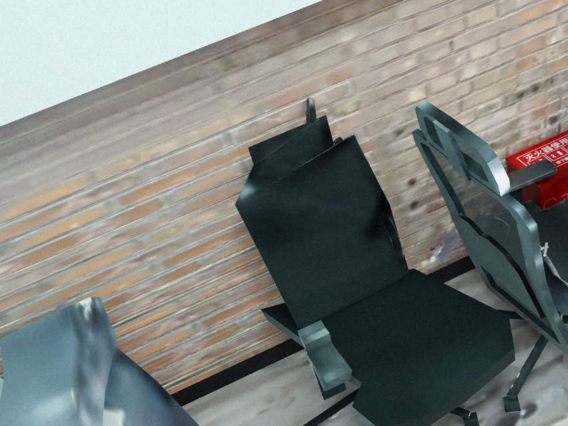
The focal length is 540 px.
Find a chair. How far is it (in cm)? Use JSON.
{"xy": [310, 187], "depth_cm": 179.9}
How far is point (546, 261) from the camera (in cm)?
175.9
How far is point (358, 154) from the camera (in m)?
1.84
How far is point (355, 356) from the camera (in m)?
1.80
